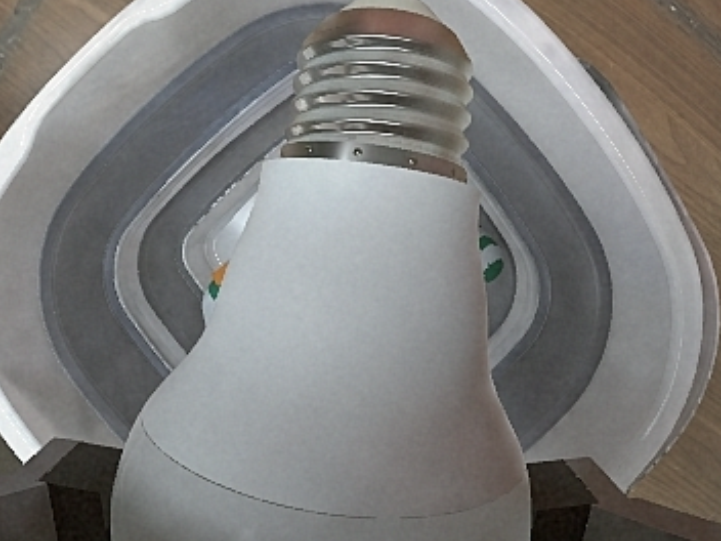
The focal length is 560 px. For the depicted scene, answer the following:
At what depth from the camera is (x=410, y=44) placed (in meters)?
0.063

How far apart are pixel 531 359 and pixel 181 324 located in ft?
0.603

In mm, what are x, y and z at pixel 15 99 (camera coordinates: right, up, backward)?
(-251, 119, -339)

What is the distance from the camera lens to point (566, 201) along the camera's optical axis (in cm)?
21.0

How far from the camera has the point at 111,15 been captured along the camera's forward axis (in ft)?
1.093

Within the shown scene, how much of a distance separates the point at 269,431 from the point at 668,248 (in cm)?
16.2

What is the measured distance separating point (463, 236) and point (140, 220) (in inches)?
8.80

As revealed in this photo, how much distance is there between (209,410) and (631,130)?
16.2cm

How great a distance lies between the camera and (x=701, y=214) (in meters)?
0.374

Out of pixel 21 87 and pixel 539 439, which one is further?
pixel 21 87

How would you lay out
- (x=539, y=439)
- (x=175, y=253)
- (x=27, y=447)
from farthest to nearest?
(x=175, y=253)
(x=539, y=439)
(x=27, y=447)

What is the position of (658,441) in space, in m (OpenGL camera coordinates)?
(0.109, -0.065, -0.180)

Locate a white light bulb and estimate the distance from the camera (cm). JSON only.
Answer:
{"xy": [341, 458], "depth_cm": 5.3}

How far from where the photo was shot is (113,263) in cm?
25.3

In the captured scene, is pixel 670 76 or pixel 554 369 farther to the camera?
pixel 670 76

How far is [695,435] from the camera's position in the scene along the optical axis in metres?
0.405

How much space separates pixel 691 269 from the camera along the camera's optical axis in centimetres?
17.1

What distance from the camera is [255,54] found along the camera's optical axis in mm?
209
